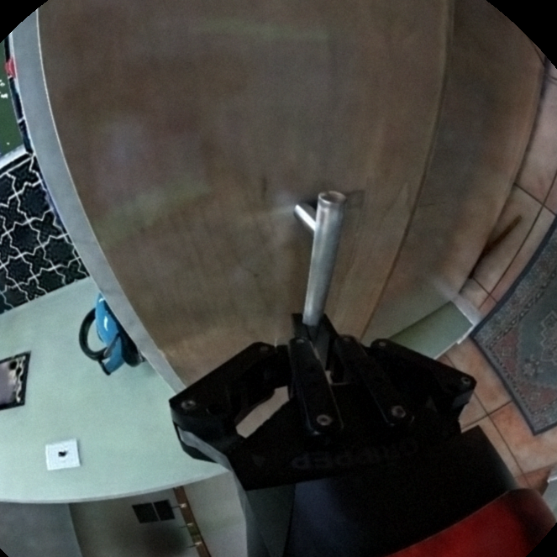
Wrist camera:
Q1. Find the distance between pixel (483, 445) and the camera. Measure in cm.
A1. It's roughly 3.3 centimeters from the lens.

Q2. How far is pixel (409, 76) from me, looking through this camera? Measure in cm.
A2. The camera is 9.0 centimeters from pixel (409, 76).

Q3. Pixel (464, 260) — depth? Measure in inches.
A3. Close to 21.9 inches.

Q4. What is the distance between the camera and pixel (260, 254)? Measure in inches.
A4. Roughly 5.2 inches.

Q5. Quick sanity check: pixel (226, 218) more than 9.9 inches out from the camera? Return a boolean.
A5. false

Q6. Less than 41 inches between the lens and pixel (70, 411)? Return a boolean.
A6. true

